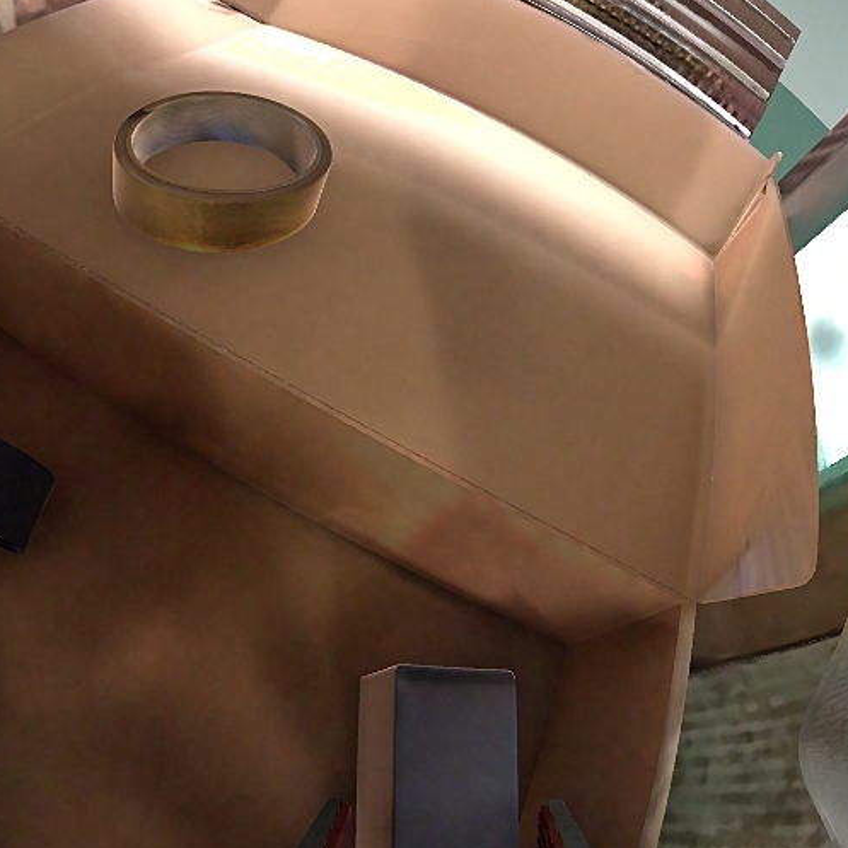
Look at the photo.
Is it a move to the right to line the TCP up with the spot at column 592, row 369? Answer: yes
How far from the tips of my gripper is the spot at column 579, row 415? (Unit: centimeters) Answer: It's 15.6 cm.
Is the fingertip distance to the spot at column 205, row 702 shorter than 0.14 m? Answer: yes
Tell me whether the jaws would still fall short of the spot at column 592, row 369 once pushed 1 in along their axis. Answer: yes
